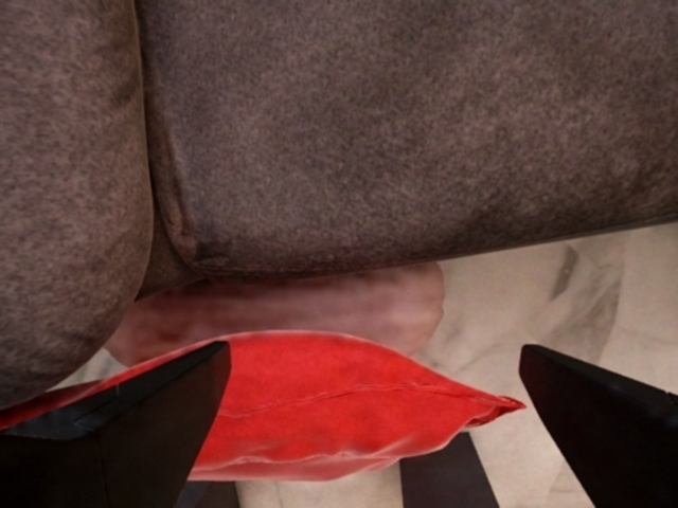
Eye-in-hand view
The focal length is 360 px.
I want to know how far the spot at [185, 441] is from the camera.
Approximately 0.082 m.

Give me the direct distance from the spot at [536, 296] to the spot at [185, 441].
That's roughly 0.702 m.

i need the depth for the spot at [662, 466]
The camera is 0.063 m from the spot at [662, 466].

